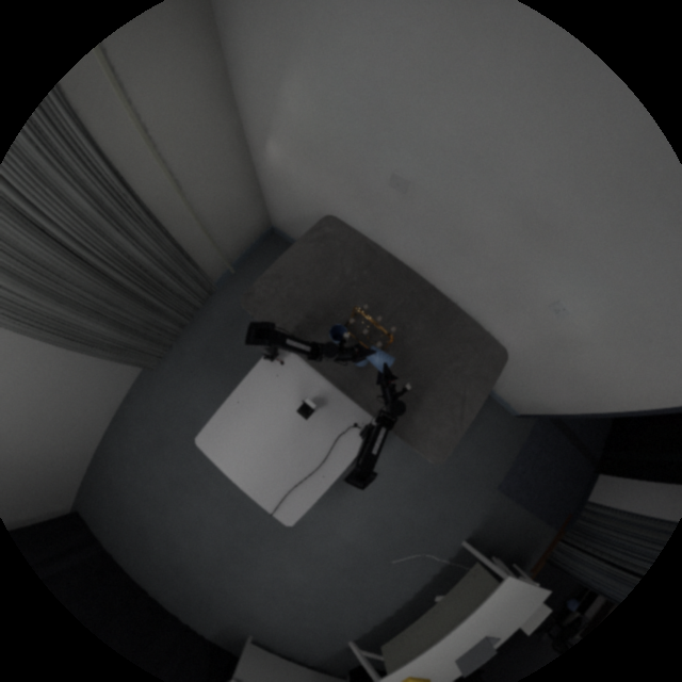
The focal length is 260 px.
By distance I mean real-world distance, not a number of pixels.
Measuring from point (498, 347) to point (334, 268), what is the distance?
1.038 meters

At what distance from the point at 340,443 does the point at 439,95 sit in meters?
1.442

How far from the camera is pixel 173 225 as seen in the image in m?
1.300

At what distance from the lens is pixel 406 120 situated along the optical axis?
2.204 feet

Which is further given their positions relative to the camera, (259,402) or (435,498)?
(435,498)

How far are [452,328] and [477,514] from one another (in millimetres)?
1769

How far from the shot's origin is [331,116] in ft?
2.709

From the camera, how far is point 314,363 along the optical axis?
1287 millimetres

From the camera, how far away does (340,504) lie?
1.798 meters

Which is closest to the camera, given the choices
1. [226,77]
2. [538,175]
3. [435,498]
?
[538,175]

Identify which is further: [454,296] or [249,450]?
[454,296]

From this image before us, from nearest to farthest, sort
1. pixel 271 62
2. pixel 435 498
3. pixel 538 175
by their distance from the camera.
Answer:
pixel 538 175, pixel 271 62, pixel 435 498

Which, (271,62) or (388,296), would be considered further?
(388,296)

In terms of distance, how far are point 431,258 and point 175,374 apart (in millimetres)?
2159

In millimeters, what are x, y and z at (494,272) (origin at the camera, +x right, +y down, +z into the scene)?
(681, -304, 1007)

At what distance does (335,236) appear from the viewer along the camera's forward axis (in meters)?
1.456

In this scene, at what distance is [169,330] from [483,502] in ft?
10.134

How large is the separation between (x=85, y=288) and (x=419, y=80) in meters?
1.781

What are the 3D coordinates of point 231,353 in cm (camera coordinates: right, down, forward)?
(-89.6, 10.0, 204.2)

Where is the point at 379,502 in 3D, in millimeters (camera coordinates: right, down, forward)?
(307, 1276, 1808)

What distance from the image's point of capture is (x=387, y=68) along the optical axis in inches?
20.10

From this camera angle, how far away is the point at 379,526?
5.761 feet

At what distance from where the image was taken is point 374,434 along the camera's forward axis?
37.01 inches
